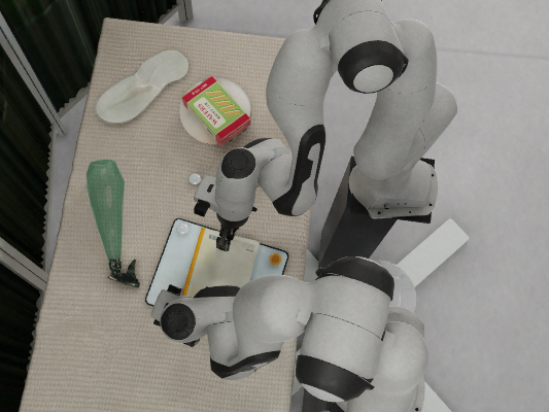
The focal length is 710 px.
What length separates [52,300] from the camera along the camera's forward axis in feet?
5.575

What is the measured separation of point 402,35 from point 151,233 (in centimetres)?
82.5

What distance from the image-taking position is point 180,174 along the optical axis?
71.28 inches

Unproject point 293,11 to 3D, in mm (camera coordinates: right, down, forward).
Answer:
(73, -763, 2797)

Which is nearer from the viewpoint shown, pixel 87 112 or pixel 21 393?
pixel 87 112

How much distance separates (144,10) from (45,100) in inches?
18.85

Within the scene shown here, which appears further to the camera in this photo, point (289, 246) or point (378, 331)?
point (289, 246)

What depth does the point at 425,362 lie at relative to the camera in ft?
3.559

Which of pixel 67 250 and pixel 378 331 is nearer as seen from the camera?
pixel 378 331

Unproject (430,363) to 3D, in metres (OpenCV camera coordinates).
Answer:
(0.523, 0.529, 2.408)

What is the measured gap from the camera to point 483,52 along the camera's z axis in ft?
9.115

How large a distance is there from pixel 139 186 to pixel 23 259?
1.663ft

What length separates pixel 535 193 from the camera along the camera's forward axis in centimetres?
261.0

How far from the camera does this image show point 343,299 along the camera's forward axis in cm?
103.4

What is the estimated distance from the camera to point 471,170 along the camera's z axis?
2.626 meters

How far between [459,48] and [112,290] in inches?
68.55

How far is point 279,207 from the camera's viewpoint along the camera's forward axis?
147.2cm
